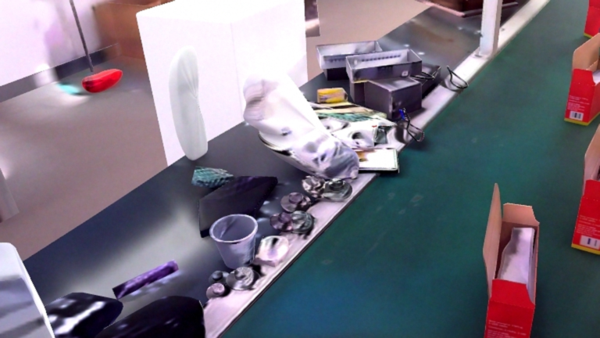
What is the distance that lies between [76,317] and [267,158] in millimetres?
469

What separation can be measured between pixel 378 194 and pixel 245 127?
39.0 cm

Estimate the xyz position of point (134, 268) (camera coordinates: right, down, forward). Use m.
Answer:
(-0.239, 0.144, 0.777)

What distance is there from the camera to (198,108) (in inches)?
40.02

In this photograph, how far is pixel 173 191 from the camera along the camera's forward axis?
0.957 metres

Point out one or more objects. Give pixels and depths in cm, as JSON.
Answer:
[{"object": "grey tray", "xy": [374, 64], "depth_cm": 124.8}, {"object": "small dark box", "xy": [394, 88], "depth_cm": 111.2}, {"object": "white bag", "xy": [299, 127], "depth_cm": 94.6}, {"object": "cup", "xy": [226, 233], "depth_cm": 77.5}]

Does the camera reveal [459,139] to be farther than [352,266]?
Yes

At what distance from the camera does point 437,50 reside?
1.502 m

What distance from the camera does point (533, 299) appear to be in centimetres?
55.2

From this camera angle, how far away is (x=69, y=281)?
2.509 feet

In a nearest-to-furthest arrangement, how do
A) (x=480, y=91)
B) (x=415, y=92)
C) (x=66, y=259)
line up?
(x=66, y=259), (x=415, y=92), (x=480, y=91)

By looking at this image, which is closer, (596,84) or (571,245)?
(571,245)

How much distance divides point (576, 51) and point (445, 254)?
1.766 ft

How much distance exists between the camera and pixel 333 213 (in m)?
0.850

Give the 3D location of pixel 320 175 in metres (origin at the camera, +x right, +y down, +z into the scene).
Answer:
(0.035, 0.011, 0.911)

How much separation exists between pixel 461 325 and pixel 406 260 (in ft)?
0.436

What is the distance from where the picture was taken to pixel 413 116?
1.135 m

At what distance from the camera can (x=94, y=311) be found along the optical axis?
0.685m
